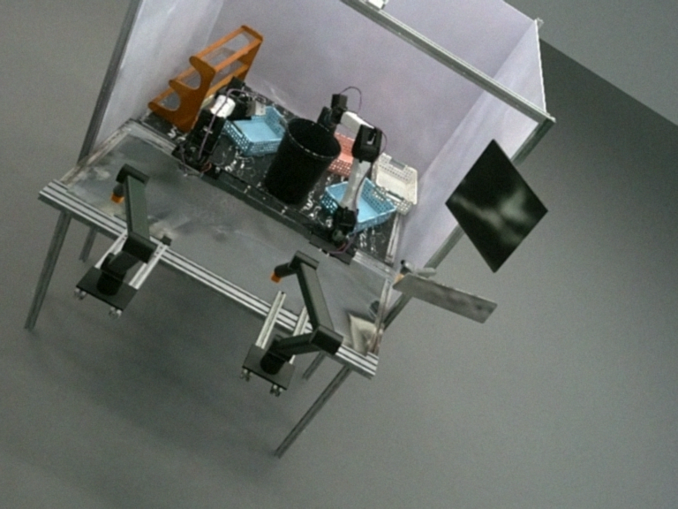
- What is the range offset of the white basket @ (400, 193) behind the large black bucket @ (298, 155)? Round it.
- By about 0.6 metres.
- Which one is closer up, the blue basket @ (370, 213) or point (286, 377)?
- Point (286, 377) is closest.
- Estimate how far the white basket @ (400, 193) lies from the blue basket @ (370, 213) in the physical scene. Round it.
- The distance is about 0.3 metres.
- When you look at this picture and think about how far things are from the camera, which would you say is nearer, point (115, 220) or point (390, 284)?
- Point (115, 220) sits closer.
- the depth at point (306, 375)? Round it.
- I'd estimate 3.2 metres.
